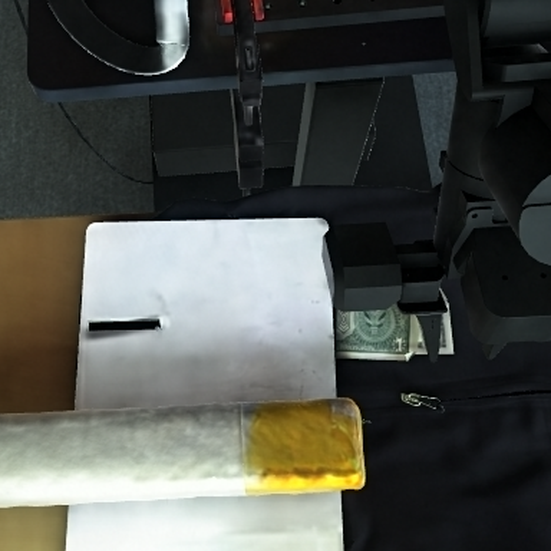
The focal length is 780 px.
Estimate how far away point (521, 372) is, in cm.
59.1
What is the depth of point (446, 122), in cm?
147.3
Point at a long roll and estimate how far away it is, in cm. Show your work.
Position in the image: (10, 462)
Edge pixels: (97, 409), (102, 501)
Size in the image = √((102 − 97)² + (501 − 409)²) = 92 px
Physical size ≈ 6.3 cm
Distance = focal length × physical size / size in the image = 780 × 6.3 / 92 = 53.4 cm
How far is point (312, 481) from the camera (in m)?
0.517
